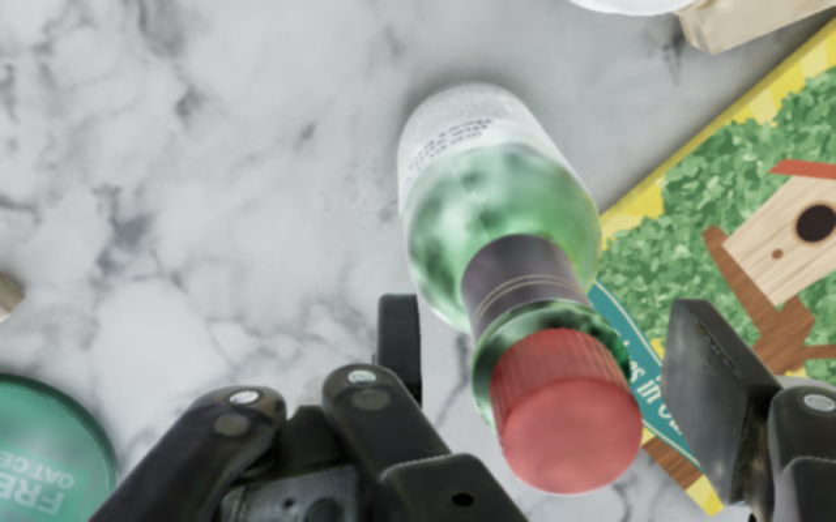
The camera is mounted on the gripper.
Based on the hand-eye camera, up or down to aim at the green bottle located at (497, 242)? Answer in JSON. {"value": "up"}
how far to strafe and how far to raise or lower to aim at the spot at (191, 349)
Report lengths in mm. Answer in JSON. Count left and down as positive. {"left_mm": 102, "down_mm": 74}
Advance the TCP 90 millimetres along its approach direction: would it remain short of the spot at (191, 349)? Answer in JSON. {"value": true}
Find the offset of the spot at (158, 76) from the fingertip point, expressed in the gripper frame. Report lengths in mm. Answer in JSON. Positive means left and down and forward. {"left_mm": 103, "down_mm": -27, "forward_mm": 140}
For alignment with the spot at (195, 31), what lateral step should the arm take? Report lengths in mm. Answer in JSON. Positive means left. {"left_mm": 90}
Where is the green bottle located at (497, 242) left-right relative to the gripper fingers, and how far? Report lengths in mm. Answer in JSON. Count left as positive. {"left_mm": 5}
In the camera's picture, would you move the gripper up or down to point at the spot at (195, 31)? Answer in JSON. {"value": "up"}
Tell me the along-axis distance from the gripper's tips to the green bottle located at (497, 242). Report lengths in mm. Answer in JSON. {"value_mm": 21}
